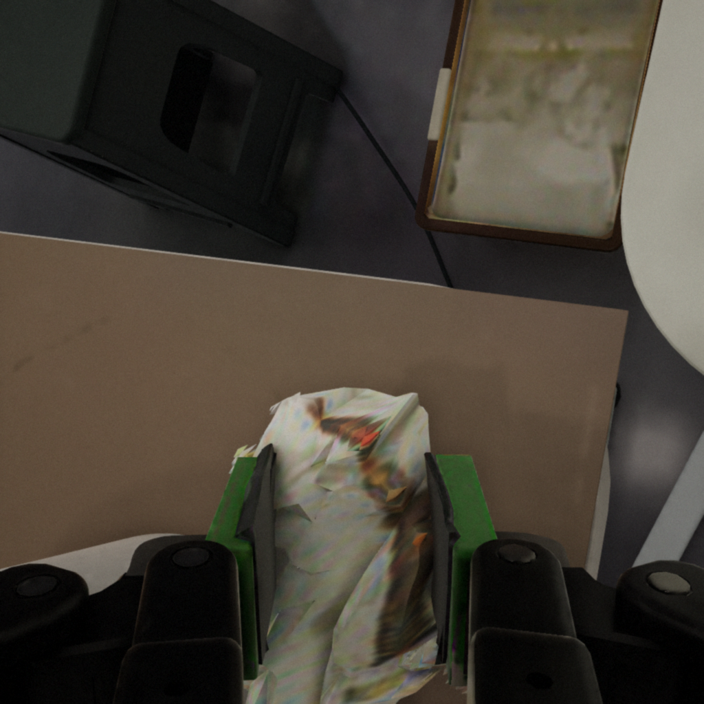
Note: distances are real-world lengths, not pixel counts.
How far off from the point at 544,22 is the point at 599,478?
2.895ft

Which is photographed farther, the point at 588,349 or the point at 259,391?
the point at 259,391

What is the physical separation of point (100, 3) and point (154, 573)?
90.2 cm

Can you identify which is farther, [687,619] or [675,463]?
[675,463]

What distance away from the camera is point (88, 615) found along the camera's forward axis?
0.313 feet

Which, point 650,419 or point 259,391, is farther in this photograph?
point 650,419

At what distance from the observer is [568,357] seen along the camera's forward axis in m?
0.176

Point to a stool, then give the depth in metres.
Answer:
[130,88], 0.918 metres

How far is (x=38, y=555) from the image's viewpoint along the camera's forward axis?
0.251m

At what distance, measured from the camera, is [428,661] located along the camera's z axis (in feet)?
0.412

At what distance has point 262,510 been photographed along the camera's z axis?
119mm

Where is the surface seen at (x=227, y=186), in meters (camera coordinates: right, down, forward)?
(-0.184, -0.244, 1.101)

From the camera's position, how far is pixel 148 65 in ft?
3.046

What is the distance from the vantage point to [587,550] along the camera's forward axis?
17.2 centimetres

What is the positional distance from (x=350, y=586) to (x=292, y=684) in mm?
20

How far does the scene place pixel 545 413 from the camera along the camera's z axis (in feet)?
0.581

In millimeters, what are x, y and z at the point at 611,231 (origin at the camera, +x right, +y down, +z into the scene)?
(301, -140, 866)

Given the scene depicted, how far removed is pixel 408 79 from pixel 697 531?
2.565 feet
